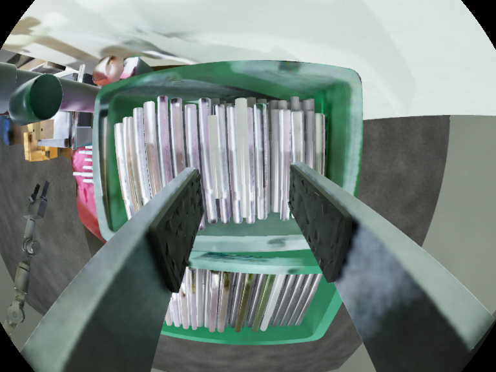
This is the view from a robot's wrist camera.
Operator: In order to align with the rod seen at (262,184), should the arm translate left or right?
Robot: right
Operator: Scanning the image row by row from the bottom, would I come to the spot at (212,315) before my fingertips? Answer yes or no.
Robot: Yes.
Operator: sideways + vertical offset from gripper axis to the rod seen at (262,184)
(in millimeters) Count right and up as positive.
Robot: (22, -36)
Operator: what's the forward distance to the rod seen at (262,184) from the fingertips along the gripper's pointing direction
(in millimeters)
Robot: 111
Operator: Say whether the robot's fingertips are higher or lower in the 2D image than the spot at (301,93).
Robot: Lower.
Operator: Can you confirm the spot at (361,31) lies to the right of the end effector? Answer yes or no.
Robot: Yes.
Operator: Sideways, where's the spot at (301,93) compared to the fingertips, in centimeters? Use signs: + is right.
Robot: 8.0
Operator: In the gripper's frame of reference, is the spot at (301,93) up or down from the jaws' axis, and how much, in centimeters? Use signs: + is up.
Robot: 7.0
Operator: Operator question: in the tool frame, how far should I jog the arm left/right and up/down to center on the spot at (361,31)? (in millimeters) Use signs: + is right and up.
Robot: (112, 129)
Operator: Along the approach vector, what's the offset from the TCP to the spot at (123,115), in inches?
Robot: 5.1
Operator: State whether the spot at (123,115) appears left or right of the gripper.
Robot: left
